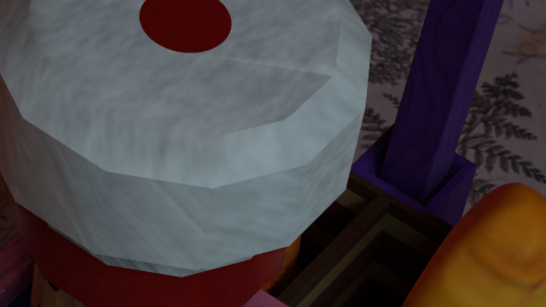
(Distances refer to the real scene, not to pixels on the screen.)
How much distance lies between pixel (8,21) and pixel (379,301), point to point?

247 mm.

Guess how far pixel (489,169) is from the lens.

946 mm.

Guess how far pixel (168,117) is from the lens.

488 mm.

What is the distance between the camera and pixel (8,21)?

503 mm.

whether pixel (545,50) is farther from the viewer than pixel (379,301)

Yes.

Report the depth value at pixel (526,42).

993 mm.

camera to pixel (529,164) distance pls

950 mm.

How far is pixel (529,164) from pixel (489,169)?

16 mm.

